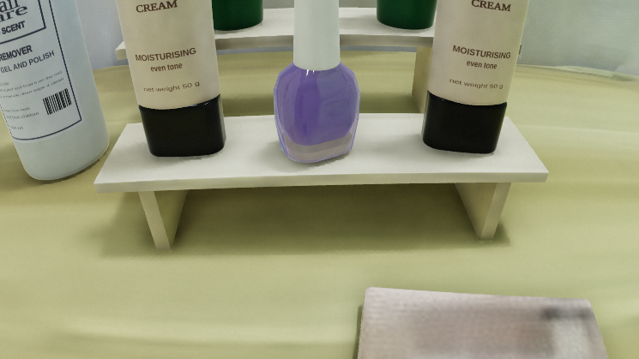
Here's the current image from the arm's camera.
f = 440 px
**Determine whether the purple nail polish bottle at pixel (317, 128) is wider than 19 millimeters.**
Yep

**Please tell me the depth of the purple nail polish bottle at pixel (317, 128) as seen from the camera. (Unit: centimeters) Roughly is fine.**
16 centimeters

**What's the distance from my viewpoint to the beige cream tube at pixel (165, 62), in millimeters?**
146 millimeters

